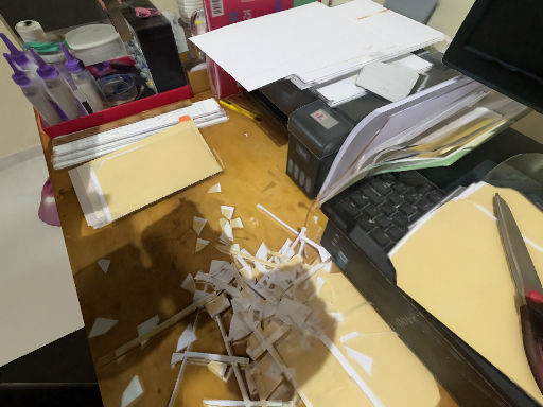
### The yellow cardstock sheet @ [115, 190]: more than 40 in from the lens or not?
No.

### depth check: the glue bottle @ [52, 110] vs the spot at pixel [423, 144], which is farther
The glue bottle @ [52, 110].

### distance from camera to the spot at pixel [521, 347]? No need to be exact.
8 in.

### Is the spot at pixel [286, 259] in excess of 20 in from the lens?
No.

